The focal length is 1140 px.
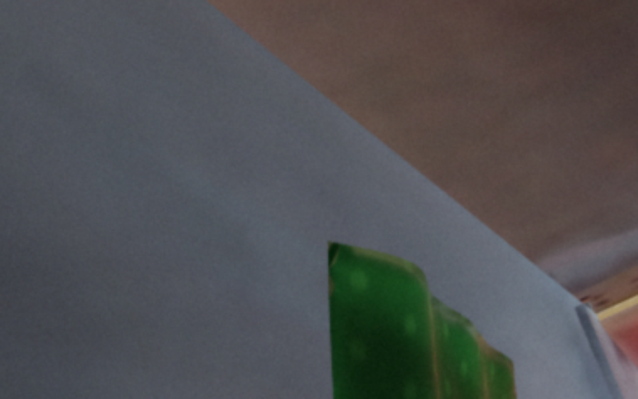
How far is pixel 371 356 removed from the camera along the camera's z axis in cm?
14.6

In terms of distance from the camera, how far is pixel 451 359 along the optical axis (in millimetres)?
180

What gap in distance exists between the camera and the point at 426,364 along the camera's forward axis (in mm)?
154

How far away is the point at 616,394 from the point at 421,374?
1.334 feet

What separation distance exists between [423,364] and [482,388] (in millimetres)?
44

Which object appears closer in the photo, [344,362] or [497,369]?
[344,362]

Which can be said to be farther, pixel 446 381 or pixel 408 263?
pixel 446 381

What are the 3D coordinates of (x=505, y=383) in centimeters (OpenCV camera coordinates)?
(3.6, 3.6, 21.8)

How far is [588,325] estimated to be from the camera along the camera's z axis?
551 millimetres

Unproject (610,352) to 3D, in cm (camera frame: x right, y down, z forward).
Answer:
(14.4, 7.6, 55.5)

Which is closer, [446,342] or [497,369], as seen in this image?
[446,342]

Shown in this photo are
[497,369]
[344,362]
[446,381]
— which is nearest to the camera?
[344,362]

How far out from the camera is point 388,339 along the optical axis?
0.148 metres

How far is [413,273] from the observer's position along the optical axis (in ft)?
0.508

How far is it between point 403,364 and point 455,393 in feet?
0.107

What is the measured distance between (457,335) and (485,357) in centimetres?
2.4

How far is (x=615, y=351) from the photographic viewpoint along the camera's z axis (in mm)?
569

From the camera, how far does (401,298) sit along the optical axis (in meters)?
0.151

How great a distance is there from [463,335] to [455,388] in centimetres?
1.0

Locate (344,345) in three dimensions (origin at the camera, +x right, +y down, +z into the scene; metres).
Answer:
(0.003, 0.018, 0.143)

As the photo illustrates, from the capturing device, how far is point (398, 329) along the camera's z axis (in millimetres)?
150

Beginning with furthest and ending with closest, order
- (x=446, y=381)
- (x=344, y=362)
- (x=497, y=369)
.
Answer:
(x=497, y=369) > (x=446, y=381) > (x=344, y=362)
